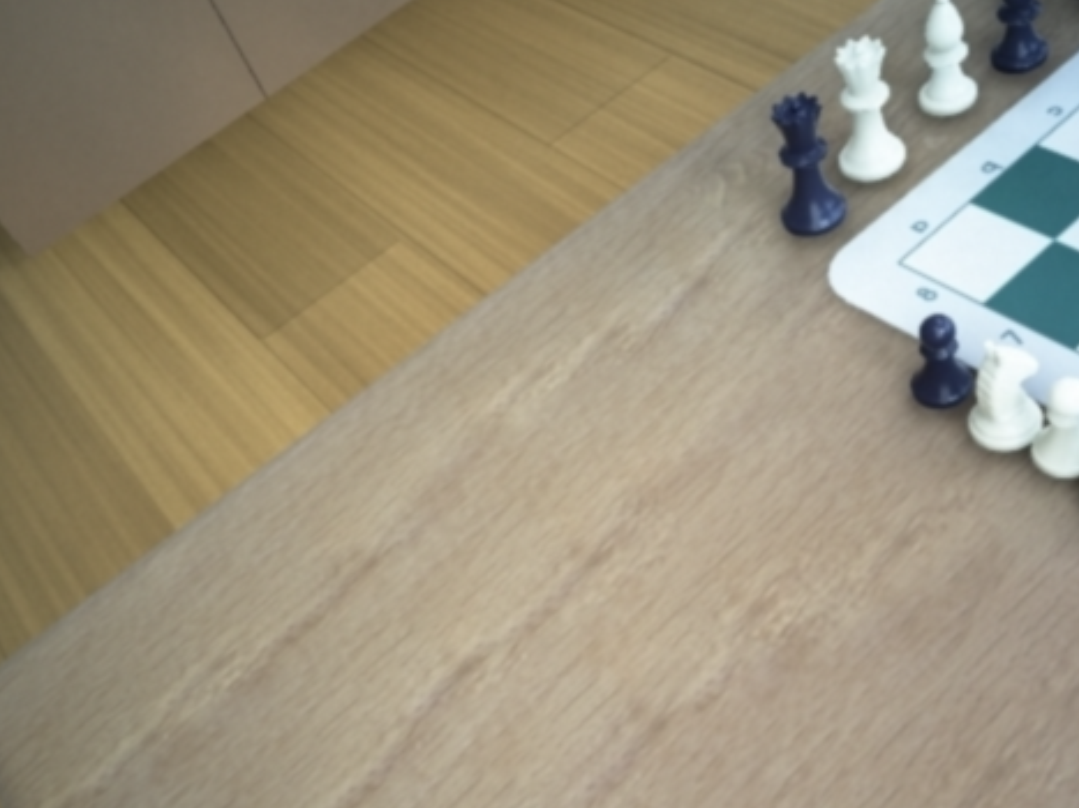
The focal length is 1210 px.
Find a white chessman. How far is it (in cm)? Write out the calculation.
Pixel: (869, 132)
Edge pixels: (866, 37), (873, 179)
Span in the image = √((873 - 866)² + (179 - 37)²) = 142 px
True span ≈ 5.3 cm
Depth = focal length × true span / span in the image = 1210 × 5.3 / 142 = 45.2 cm
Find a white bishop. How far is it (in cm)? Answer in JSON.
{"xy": [948, 98], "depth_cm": 48.5}
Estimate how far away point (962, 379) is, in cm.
40.0
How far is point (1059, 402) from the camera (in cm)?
35.6
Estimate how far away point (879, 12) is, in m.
0.545
